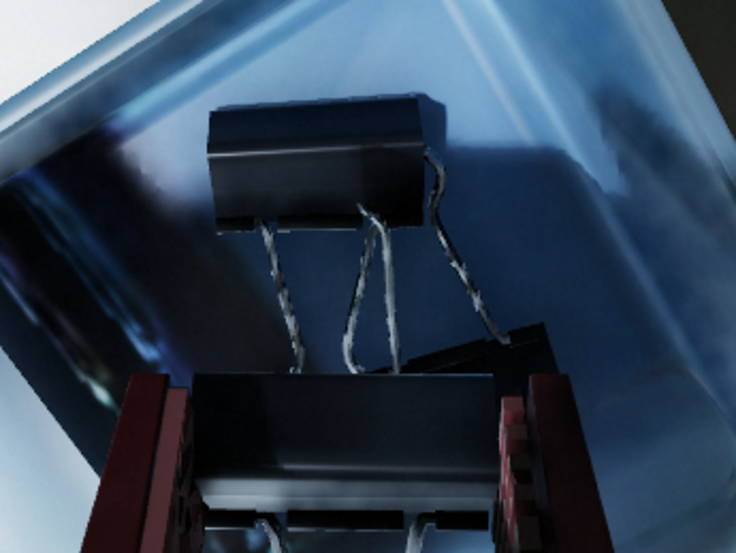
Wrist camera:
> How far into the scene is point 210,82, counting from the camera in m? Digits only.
0.212
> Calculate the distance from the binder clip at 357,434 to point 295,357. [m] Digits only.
0.084
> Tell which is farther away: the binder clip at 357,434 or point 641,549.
point 641,549
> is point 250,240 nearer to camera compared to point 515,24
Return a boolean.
false
